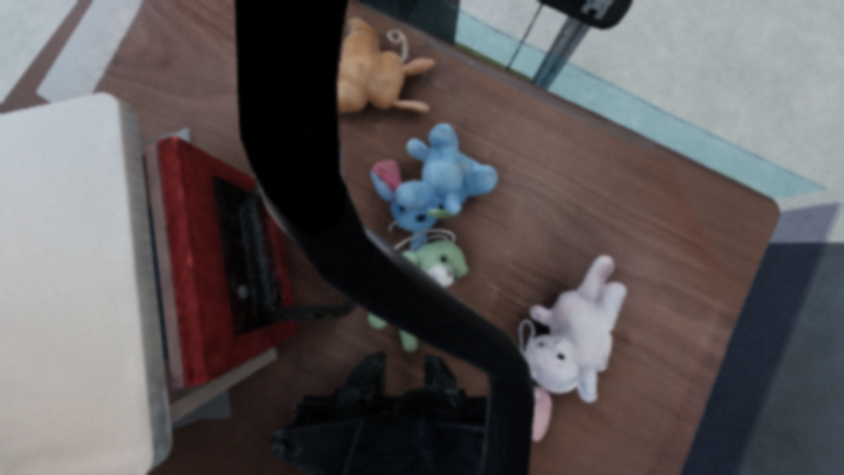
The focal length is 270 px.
the orange stuffed toy at (383, 73) forward separation from the jaw tips along the approach axis: 1.6 centimeters
the spot at (287, 263) forward separation from the jaw tips along the approach axis: 2.8 centimeters
the spot at (370, 134) forward separation from the jaw tips along the approach axis: 3.7 centimeters
the spot at (376, 53) forward separation from the jaw tips along the approach axis: 2.0 centimeters
gripper-frame up/down to the orange stuffed toy at (383, 73): Up: 20.2 centimeters
